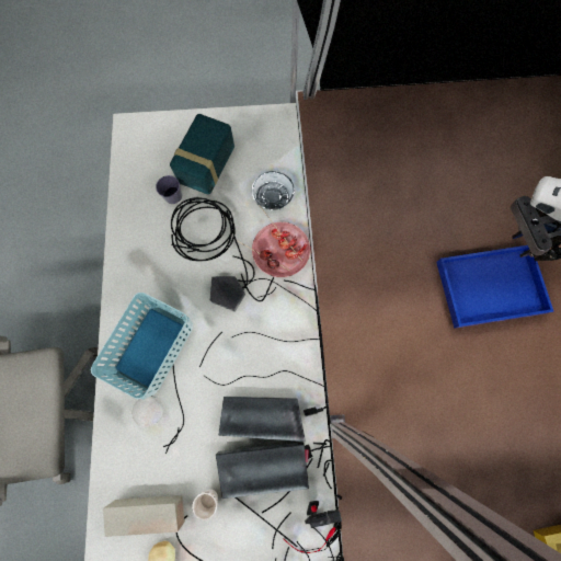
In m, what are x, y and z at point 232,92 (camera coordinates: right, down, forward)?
(-0.283, -1.116, 2.327)

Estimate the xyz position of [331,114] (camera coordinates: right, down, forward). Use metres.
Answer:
(0.188, -0.614, 1.449)

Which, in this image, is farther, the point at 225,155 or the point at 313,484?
the point at 225,155

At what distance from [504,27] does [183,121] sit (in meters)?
1.12

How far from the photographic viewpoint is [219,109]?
1467mm

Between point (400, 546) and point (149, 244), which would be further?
point (149, 244)

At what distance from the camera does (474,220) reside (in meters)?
1.34

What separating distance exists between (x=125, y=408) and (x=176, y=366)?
0.20 m

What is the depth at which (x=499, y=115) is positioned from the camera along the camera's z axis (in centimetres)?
144.3

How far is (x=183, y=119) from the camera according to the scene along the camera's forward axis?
1456 millimetres

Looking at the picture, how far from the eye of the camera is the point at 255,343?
4.091 feet

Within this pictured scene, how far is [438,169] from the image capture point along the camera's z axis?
4.559ft

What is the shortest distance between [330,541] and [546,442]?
2.291 feet

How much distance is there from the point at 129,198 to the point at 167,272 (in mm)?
308

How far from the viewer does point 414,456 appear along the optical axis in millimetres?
1153

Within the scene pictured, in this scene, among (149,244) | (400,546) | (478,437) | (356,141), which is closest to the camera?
(400,546)

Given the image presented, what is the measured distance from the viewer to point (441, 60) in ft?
4.54
